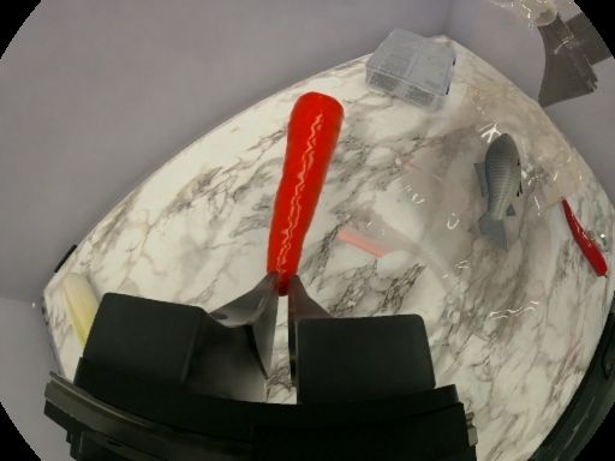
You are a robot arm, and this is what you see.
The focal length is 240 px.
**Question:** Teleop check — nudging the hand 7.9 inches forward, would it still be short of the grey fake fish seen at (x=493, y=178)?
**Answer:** no

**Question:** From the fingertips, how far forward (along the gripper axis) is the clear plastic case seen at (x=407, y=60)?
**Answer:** roughly 13.1 inches

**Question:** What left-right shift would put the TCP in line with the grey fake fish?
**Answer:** right by 10.4 inches

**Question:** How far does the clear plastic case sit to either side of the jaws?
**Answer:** right by 7.2 inches

